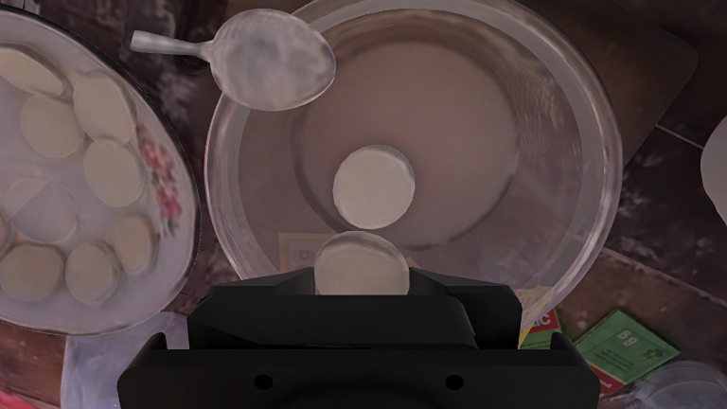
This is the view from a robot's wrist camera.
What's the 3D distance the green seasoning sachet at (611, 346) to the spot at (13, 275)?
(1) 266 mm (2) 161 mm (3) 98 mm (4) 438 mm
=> (4)
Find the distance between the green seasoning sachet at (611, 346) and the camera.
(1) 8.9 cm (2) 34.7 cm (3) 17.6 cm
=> (2)
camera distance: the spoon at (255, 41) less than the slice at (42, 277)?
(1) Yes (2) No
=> (1)
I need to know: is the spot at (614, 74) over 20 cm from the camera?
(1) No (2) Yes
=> (2)
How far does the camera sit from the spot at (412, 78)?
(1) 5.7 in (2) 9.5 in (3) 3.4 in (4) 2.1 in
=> (2)
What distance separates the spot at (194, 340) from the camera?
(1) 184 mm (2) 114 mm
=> (2)
